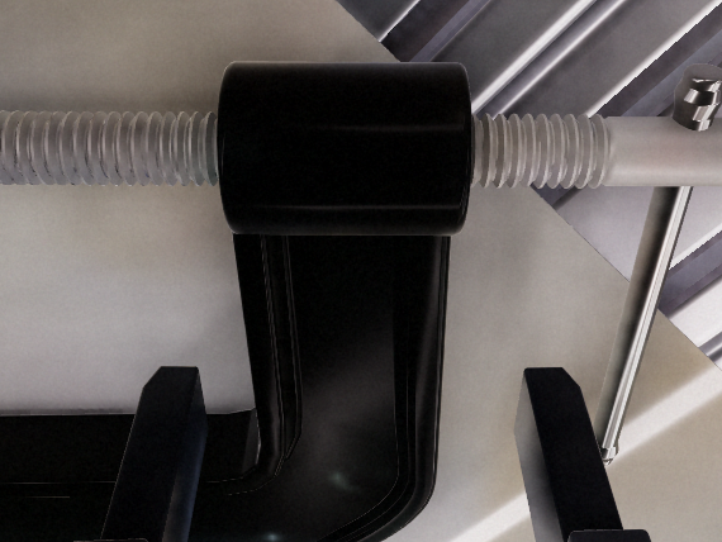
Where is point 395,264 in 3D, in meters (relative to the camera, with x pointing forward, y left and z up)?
(0.137, -0.006, 0.001)

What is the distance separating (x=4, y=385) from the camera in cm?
18.3

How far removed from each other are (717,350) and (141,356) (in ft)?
0.437

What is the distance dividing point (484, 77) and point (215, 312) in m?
0.077

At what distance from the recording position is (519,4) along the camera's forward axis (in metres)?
0.137

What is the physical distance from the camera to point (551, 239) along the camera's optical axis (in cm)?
16.1

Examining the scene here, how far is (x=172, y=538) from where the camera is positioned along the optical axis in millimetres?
115

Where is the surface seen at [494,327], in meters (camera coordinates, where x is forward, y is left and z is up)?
(0.173, -0.030, -0.013)

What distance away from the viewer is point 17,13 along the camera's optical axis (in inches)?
5.43

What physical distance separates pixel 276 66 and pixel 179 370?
0.180 ft

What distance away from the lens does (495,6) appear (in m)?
0.138

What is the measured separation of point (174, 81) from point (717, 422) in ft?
0.486

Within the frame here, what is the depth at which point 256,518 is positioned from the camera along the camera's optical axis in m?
0.189

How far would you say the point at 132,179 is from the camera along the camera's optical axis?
125 millimetres

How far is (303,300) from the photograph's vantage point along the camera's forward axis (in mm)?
143

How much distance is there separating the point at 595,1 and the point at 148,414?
108 millimetres

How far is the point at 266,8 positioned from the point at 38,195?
0.061 m

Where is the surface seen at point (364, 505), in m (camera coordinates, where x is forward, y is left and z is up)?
(0.185, -0.001, -0.056)
